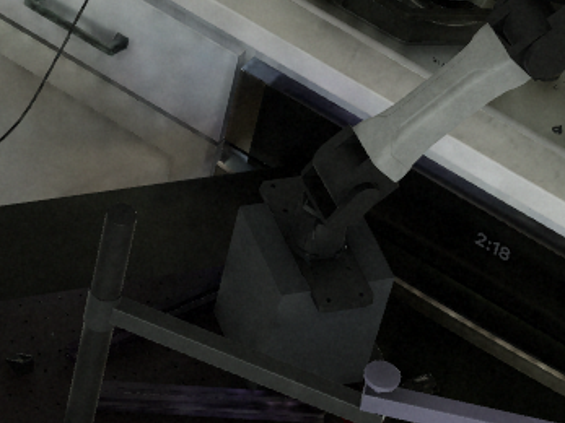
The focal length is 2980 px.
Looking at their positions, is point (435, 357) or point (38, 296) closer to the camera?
point (38, 296)

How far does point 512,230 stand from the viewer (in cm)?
360.8

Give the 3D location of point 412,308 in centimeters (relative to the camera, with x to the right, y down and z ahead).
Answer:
(16.6, 12.3, 378.4)

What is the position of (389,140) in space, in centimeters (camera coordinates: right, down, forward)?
(11.9, -7.8, 329.6)

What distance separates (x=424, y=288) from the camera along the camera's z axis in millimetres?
3752

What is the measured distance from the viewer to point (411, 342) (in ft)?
12.538

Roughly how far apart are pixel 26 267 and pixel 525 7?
2.323ft

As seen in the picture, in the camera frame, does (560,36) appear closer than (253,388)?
Yes

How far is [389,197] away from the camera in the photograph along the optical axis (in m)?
3.693

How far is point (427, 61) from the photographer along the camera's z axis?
11.948ft

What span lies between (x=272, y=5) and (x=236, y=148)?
22.2 cm

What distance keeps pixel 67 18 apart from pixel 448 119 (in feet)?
2.406

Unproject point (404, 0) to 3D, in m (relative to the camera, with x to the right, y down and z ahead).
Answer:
(0.154, -0.266, 3.750)

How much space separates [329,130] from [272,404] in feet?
1.348

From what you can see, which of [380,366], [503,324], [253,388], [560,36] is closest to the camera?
[380,366]

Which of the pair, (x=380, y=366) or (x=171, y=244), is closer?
(x=380, y=366)

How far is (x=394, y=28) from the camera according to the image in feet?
12.180

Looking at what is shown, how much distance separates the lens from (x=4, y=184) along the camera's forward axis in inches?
162.36

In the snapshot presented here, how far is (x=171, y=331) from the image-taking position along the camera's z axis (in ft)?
9.259

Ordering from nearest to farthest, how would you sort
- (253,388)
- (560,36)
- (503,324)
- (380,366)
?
(380,366)
(560,36)
(253,388)
(503,324)

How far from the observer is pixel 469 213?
3.632 metres

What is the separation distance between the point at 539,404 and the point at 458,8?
1.684ft

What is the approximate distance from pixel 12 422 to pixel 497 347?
64.1cm
